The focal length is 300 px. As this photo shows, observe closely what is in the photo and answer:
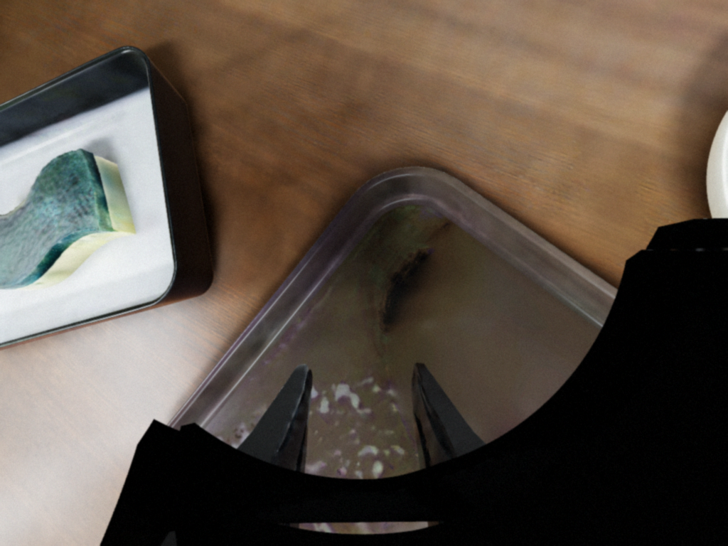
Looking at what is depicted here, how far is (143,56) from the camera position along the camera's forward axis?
206 mm

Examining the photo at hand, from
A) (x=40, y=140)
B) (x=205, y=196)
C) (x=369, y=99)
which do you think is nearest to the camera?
(x=369, y=99)

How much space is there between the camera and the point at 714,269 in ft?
0.04

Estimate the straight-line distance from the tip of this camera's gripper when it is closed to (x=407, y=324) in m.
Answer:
0.08

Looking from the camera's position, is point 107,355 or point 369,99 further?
point 107,355

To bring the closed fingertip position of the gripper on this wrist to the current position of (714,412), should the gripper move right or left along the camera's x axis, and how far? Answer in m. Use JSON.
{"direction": "right", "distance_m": 0.016}

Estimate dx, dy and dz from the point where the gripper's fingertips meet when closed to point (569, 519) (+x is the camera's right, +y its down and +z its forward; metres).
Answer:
(0.010, -0.027, -0.097)

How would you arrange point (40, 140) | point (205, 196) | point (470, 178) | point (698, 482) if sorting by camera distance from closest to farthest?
point (698, 482) → point (470, 178) → point (205, 196) → point (40, 140)

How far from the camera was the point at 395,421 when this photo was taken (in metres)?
0.18

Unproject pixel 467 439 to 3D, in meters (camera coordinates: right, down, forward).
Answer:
(0.025, 0.040, 0.072)

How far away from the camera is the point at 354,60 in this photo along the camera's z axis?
0.22 m

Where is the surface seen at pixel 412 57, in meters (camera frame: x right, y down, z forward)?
(0.034, -0.152, 0.208)

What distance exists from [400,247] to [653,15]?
0.20 meters

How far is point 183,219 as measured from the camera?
19.7 cm

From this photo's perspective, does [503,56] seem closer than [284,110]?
Yes

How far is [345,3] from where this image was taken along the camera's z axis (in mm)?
223

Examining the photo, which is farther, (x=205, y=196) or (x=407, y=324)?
(x=205, y=196)

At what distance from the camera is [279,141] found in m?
0.22

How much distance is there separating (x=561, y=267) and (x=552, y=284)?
0.01 m

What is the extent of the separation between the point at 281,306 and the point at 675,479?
0.20 metres

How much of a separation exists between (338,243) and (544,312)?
13.1 centimetres

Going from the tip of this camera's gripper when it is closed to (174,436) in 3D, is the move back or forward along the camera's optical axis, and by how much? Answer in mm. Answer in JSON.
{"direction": "back", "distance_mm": 96}

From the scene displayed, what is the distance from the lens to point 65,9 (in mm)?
288

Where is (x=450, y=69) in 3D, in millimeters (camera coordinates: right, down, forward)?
(59, -139, 201)

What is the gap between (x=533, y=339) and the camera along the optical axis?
0.17m

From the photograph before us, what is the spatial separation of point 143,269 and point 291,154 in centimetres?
14.2

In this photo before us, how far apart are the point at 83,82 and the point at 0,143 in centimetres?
11.4
